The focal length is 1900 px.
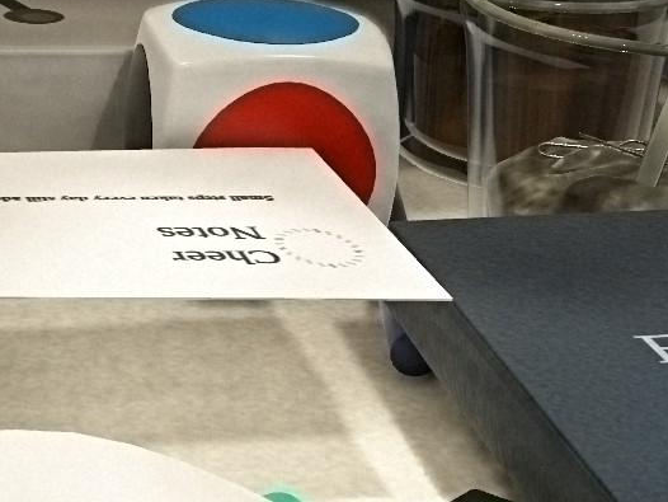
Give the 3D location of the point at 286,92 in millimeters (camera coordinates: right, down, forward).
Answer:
(-10, -32, 382)

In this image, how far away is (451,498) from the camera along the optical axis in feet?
1.066

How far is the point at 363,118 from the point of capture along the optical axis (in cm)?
38.9

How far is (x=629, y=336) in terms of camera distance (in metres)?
0.326

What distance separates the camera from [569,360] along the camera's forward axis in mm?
314

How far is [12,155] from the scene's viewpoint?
0.364 metres

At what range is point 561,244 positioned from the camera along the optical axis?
1.196 ft

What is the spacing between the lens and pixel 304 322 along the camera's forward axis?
15.40 inches

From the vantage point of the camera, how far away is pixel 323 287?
314mm

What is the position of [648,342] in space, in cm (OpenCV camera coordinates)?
(5.3, 1.5, 32.4)

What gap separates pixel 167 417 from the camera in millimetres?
344

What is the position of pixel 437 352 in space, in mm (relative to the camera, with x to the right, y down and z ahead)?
(18, 18, 341)

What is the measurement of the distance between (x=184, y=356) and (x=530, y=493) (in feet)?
0.307
